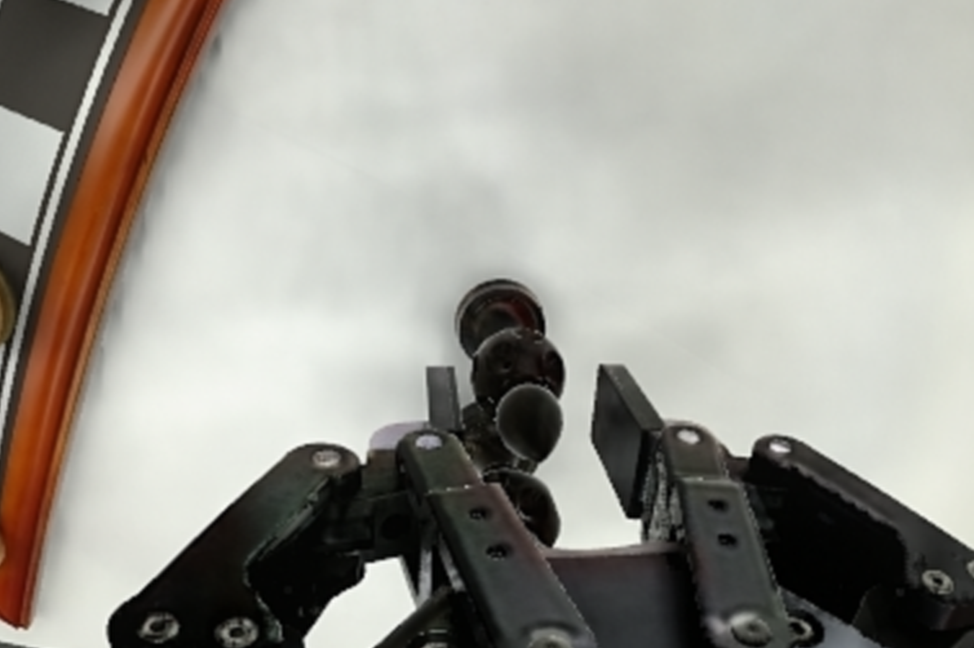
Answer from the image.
**Question:** The surface at (73, 264): left or right of the hand?
**Answer:** left

**Question:** The surface at (197, 484): left or right of the hand?
**Answer:** left

**Question:** The surface at (970, 334): left or right of the hand?
**Answer:** right

**Question:** how far do I still have to push forward to be even with the surface at (970, 334)
**Answer:** approx. 60 millimeters

**Question:** Question for the scene: gripper goes 70 millimeters ahead in its facing direction — is the surface at (73, 264) still beyond it? Answer yes or no.
**Answer:** no

**Question:** Measure how far the surface at (970, 334) sits above or below the gripper's centerline in the wrist view.
**Answer:** 2 millimeters up

